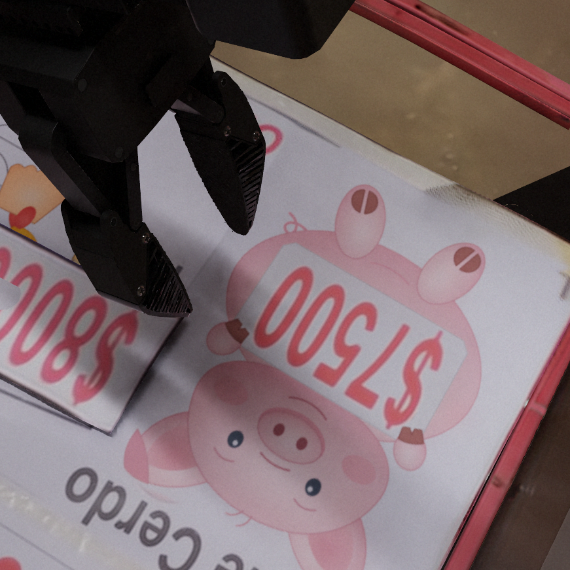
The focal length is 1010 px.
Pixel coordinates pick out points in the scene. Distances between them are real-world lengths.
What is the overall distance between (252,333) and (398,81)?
1.144m

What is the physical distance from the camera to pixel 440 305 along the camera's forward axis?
64.9 centimetres

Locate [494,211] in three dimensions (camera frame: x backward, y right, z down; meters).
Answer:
(-0.680, 0.140, -0.049)

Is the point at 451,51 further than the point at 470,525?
Yes

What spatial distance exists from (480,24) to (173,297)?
4.631ft

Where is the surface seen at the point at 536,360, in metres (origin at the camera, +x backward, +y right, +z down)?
(-0.644, 0.160, 0.048)

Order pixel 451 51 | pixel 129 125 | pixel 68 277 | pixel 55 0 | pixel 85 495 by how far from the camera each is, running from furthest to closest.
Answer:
pixel 451 51
pixel 68 277
pixel 85 495
pixel 129 125
pixel 55 0

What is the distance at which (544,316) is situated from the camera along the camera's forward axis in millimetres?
654

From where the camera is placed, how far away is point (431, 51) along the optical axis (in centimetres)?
76.2

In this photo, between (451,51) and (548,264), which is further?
(451,51)

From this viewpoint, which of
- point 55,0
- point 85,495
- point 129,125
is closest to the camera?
point 55,0

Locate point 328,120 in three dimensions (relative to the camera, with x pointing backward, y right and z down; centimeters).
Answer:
(-70.1, 3.0, -11.3)

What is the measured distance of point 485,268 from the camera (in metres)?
0.660

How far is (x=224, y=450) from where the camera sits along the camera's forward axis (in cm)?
60.1

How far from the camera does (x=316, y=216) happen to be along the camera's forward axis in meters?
0.665

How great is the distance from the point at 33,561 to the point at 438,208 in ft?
1.105

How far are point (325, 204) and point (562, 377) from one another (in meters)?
0.188

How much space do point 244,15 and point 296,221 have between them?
361 millimetres

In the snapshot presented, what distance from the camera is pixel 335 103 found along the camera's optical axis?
1668mm

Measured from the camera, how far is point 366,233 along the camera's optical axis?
66.3 cm

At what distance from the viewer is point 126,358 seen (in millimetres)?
616

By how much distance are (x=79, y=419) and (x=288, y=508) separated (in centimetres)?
13.5

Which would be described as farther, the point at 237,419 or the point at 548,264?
the point at 548,264
